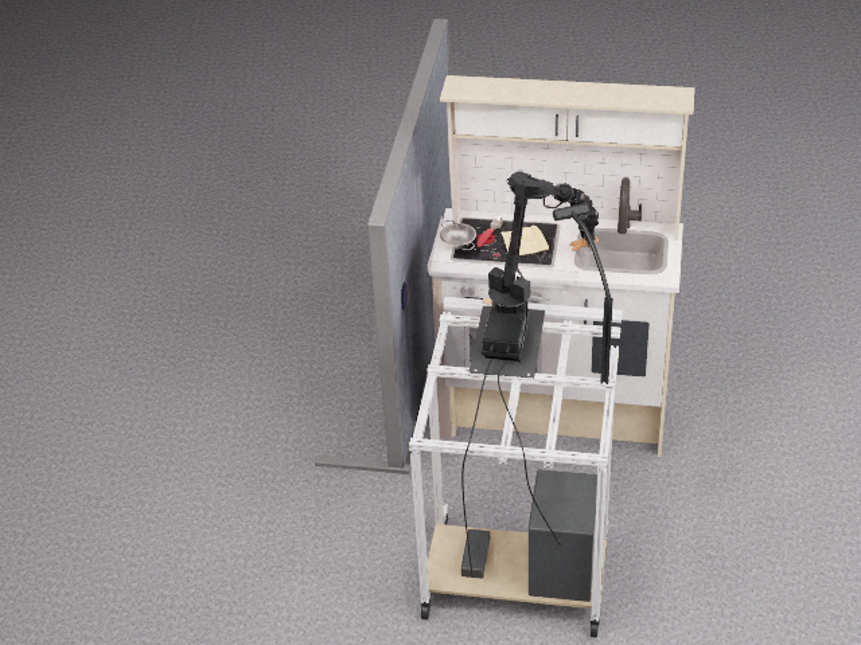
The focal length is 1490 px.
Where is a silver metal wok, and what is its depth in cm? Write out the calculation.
Position in the image: (459, 231)
Edges: (440, 232), (476, 237)
Span in pixels = √((476 - 440)² + (237 - 232)²) = 36 px
Actual span ≈ 9.9 cm
Depth = focal length · actual span / span in pixels = 1490 · 9.9 / 36 = 409.8 cm
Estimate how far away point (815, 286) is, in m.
4.835
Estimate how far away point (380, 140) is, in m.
5.590
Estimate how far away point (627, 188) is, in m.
3.890
